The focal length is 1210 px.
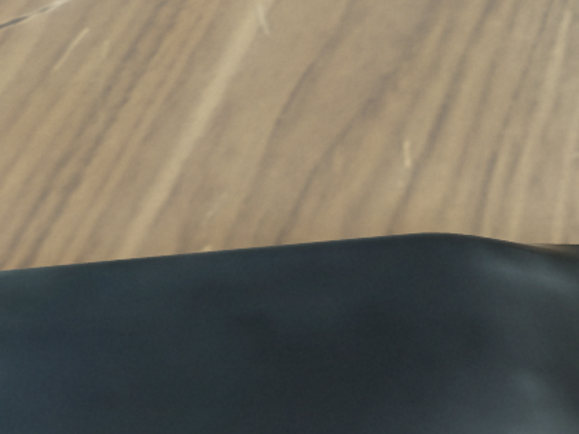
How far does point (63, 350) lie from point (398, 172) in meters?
0.09

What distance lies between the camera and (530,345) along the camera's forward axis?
0.630ft

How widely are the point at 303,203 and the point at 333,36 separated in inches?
2.38

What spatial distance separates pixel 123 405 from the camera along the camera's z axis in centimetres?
17.7

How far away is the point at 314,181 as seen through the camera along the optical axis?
9.83 inches

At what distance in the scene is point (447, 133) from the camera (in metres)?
0.26

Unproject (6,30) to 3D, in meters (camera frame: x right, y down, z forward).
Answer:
(-0.069, -0.046, 0.291)

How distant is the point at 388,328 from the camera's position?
7.46 inches

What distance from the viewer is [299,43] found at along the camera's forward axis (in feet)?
0.94

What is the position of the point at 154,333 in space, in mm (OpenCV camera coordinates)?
(-21, 18, 188)

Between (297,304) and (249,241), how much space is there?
0.04 m

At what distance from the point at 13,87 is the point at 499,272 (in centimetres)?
12.6

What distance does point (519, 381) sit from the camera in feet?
0.61

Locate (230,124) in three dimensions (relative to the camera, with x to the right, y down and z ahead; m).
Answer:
(-0.013, -0.020, 0.264)

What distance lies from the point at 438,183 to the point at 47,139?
0.08 metres

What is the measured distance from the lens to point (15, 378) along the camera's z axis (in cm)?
18.0

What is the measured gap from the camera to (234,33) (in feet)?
0.95
